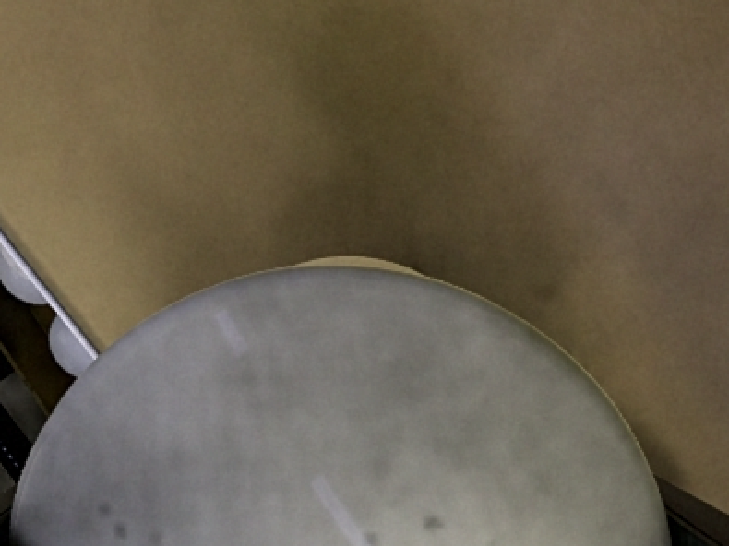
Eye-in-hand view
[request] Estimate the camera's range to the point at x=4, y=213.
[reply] 0.172 m
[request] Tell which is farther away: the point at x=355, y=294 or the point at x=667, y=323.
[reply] the point at x=667, y=323
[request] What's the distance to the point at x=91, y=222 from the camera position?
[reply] 0.173 m
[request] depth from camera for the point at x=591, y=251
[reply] 0.182 m
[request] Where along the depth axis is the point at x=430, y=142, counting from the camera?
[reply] 0.176 m
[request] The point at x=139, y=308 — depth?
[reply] 0.177 m
